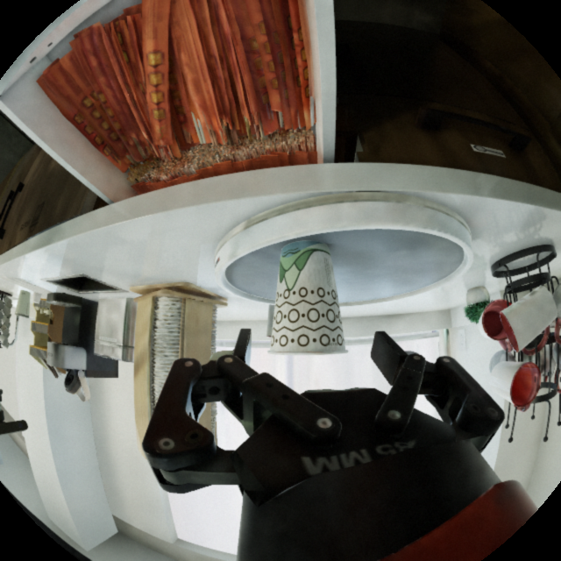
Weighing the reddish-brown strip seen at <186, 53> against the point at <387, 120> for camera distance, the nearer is the reddish-brown strip seen at <186, 53>.
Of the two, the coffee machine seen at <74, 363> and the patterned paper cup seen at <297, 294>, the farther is the coffee machine.
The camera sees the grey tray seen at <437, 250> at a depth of 27.4 centimeters.
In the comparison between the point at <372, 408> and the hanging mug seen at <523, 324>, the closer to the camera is the point at <372, 408>.
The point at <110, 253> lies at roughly 33.9 centimeters from the camera.
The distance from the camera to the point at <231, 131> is 27.1 centimeters.
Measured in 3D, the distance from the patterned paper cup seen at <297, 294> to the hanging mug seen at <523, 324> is 40.4 centimeters.
